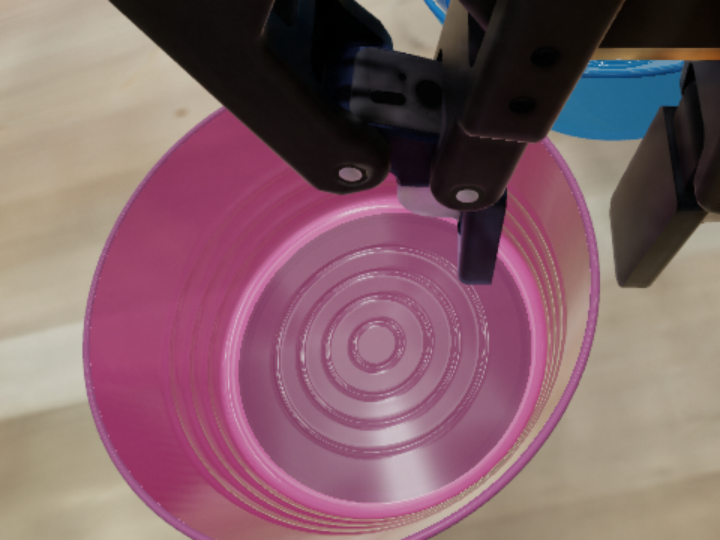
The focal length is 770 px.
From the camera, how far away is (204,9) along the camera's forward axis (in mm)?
86

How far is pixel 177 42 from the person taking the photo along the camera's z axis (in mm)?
92

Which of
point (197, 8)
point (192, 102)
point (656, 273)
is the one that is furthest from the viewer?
point (192, 102)

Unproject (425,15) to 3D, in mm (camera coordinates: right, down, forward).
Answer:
(22, -86, 258)

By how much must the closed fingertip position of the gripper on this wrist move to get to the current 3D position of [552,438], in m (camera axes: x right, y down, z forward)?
(0.007, 0.048, 0.025)

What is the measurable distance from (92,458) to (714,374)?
0.173 metres

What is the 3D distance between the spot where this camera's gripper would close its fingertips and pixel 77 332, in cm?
15.5

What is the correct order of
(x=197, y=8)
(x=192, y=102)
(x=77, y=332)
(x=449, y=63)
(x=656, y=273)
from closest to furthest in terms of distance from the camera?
(x=197, y=8), (x=449, y=63), (x=656, y=273), (x=77, y=332), (x=192, y=102)

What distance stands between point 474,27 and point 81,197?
20.1cm

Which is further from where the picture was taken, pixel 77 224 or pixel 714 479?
pixel 77 224

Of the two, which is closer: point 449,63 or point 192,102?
point 449,63

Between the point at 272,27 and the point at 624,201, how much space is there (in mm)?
92

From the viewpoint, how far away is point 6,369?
0.816ft

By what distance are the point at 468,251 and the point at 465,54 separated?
0.052 metres

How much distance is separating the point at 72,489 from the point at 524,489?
0.128 meters

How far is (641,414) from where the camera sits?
18.8 cm

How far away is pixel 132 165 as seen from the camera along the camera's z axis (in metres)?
0.268

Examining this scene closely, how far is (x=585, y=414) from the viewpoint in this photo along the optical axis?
19.2 cm

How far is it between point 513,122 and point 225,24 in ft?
0.121

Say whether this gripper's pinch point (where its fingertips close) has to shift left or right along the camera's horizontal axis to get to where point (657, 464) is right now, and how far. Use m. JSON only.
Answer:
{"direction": "right", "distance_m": 0.030}

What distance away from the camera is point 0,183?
282mm

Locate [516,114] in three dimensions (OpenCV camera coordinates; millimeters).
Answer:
(20, -19, 95)

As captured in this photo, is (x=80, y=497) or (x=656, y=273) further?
(x=80, y=497)

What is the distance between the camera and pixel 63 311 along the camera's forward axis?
9.90 inches

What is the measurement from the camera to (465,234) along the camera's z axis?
14.2 centimetres

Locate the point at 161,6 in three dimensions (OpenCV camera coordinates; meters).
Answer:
(-0.022, -0.029, 0.087)

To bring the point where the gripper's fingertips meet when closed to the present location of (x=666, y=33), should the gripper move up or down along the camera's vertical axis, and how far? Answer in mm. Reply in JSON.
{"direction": "up", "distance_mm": 23}
